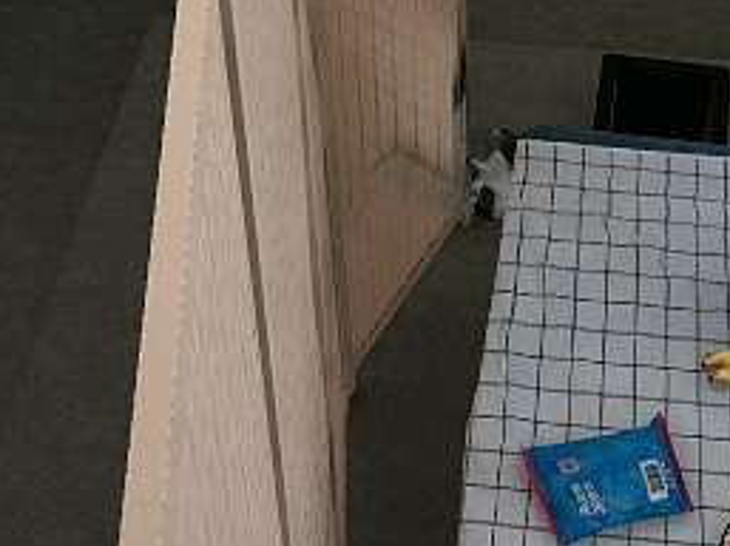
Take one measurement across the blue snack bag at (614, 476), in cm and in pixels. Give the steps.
Real size ≈ 15.8 cm
Edges: (537, 497), (675, 460)
Apparent size = √((675 - 537)² + (497 - 460)²) = 143 px
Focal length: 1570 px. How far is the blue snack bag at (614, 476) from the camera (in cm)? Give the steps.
Depth = focal length · real size / apparent size = 1570 · 15.8 / 143 = 173.5 cm
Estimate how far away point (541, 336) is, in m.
1.848
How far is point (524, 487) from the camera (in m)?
1.701
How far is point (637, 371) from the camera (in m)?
1.822
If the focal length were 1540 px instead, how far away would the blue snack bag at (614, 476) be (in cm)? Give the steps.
Depth = focal length · real size / apparent size = 1540 · 15.8 / 143 = 170.2 cm
